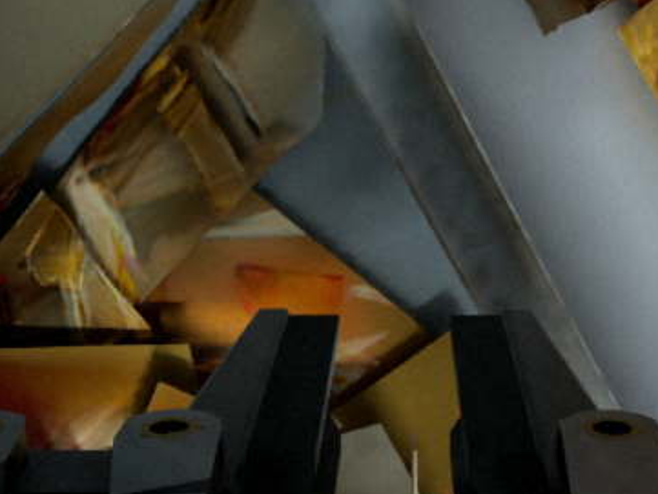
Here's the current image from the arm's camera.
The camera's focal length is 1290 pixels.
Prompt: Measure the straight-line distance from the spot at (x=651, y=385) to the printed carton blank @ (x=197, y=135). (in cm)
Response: 15.9

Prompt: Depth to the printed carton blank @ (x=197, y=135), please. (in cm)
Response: 32.9

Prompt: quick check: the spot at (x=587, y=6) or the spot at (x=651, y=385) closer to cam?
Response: spot at (x=587, y=6)

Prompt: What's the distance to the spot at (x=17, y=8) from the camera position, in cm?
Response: 30.1

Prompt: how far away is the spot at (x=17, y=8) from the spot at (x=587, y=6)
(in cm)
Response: 13.3

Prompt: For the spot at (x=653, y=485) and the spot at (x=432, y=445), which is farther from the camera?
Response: spot at (x=432, y=445)

